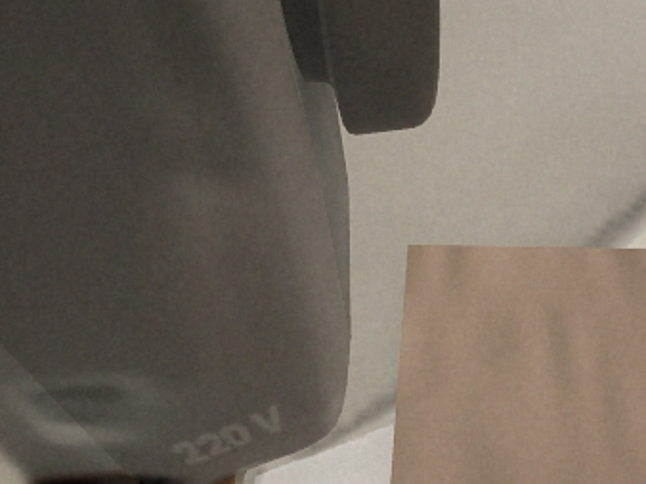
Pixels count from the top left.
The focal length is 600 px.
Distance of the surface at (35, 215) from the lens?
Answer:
71 millimeters
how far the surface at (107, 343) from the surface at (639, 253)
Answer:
134 millimeters
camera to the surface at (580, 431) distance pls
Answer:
118 millimeters
